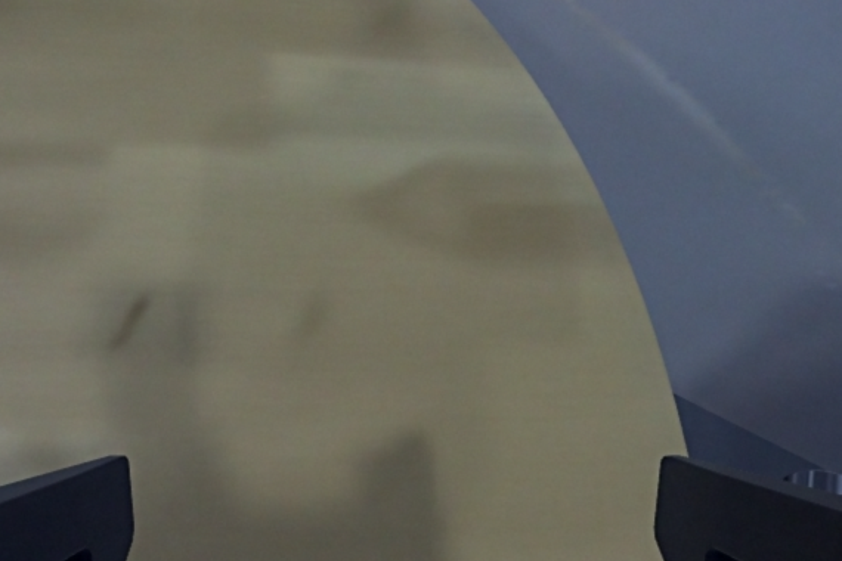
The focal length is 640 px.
Give the depth of the spot at (436, 520) relative to the camera. [inches] The depth is 7.5 inches.
Which way is the spot at (436, 520) from the gripper, left or right? Easy: right.
